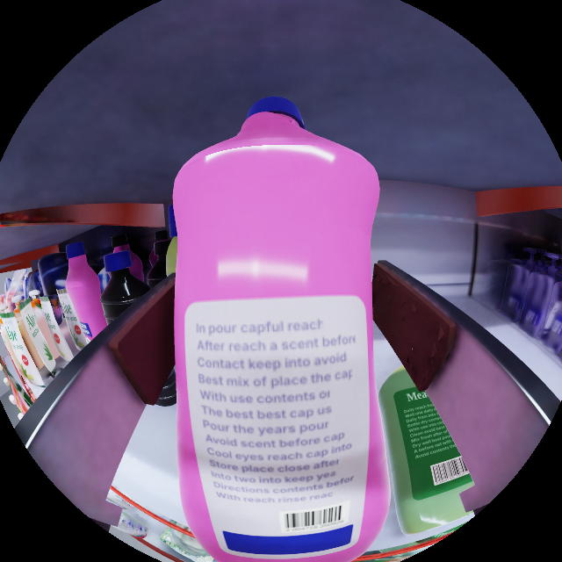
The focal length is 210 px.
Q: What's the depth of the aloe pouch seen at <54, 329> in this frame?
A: 21.9 cm.
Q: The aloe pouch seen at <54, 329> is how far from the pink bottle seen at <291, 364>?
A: 46.8 cm.
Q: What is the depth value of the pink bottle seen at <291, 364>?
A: 4.3 cm.
